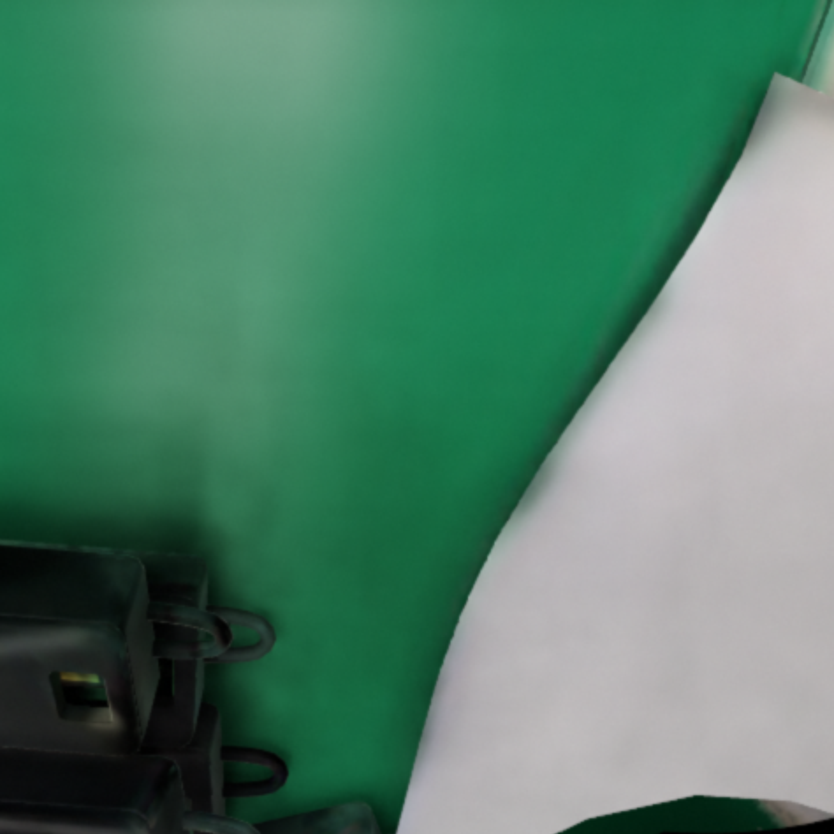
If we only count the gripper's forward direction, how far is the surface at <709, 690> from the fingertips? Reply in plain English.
Close to 11.5 cm.
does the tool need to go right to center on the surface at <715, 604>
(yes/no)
Yes
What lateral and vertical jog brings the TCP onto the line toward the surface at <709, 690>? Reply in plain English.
Go 5.6 cm right and 10.2 cm down.
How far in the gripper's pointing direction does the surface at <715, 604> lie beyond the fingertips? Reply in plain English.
Around 11.5 cm to go.
